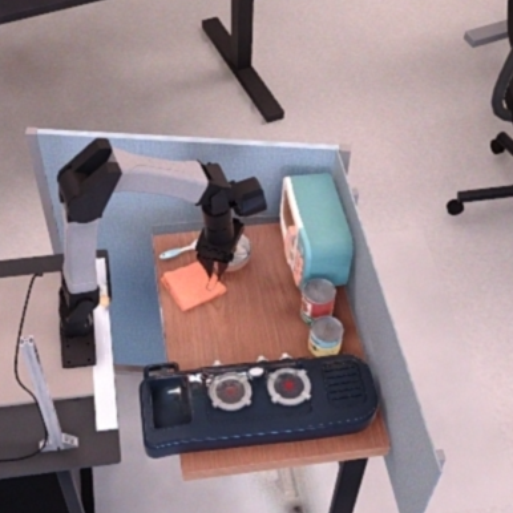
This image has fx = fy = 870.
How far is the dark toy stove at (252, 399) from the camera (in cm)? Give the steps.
Real size ~ 44.8 cm
Endpoints: (141, 412), (374, 385)
Apparent size = sqrt((374 - 141)**2 + (412 - 385)**2) = 235 px
Depth = focal length * real size / apparent size = 870 * 44.8 / 235 = 165.9 cm
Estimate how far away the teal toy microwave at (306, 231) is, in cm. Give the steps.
Real size ~ 14.0 cm
Endpoints: (283, 235), (348, 226)
Apparent size = sqrt((348 - 283)**2 + (235 - 226)**2) = 66 px
Depth = focal length * real size / apparent size = 870 * 14.0 / 66 = 184.5 cm
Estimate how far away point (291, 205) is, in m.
1.813
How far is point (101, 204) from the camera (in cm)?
149.5
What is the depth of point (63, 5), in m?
2.500
